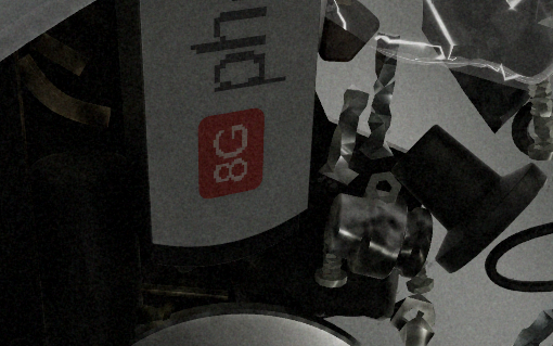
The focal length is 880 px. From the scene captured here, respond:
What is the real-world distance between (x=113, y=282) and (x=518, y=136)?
0.05 m

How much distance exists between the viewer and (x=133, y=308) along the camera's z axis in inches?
3.99

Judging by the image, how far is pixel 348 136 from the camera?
0.328 feet

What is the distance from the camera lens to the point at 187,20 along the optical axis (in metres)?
0.08

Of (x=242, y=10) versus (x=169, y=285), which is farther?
(x=169, y=285)

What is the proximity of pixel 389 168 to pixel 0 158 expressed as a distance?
0.04 metres

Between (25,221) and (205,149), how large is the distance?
21mm

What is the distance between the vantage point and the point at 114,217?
9.6 cm

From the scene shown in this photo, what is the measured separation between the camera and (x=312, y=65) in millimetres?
89

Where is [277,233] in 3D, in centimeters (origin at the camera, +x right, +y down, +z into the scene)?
(0.0, 0.7, 9.9)

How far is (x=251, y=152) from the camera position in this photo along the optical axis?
0.09 meters

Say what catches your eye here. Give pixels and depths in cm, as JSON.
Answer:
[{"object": "black knob", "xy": [490, 201], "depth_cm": 9.7}]

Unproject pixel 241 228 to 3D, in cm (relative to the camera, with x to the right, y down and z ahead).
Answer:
(-0.4, 0.6, 9.5)

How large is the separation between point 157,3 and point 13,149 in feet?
0.07

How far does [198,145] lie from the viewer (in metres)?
0.09

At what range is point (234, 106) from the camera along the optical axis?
87 millimetres
